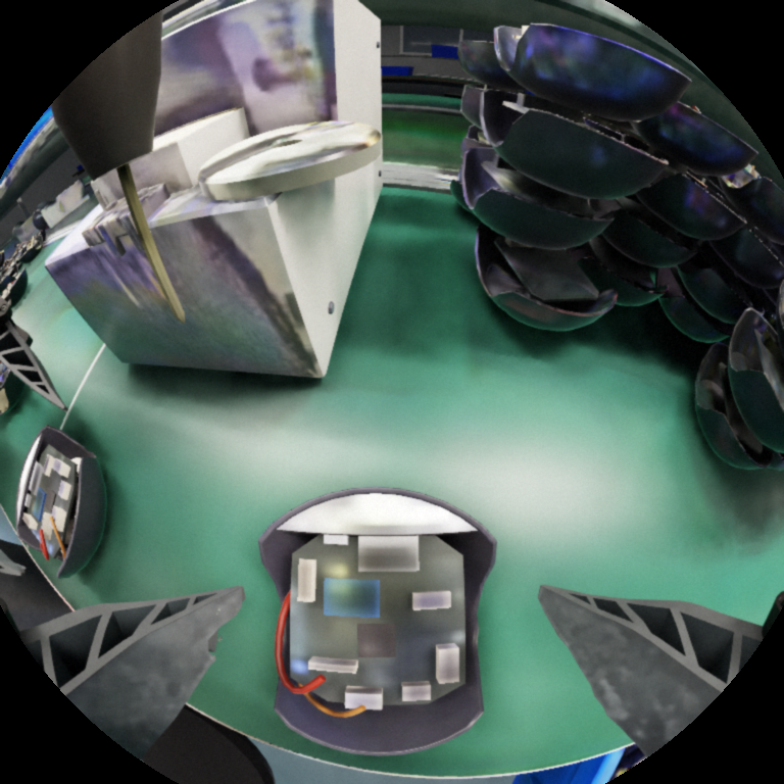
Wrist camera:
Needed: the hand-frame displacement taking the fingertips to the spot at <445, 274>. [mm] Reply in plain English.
To touch the spot at <445, 274>, the robot must shift its gripper 31mm to the right, 128mm up and 94mm forward.
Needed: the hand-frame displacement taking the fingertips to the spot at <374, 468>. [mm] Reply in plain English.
To touch the spot at <374, 468>, the robot must shift its gripper 7mm to the left, 29mm up and 45mm forward.
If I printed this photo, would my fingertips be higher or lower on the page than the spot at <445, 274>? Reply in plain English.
In the photo, the fingertips appear lower than the spot at <445, 274>.
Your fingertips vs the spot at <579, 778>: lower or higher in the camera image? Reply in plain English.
The fingertips are higher in the camera image.
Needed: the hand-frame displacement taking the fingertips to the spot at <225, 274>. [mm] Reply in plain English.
To touch the spot at <225, 274>, the robot must shift its gripper 48mm to the left, 90mm up and 5mm forward.
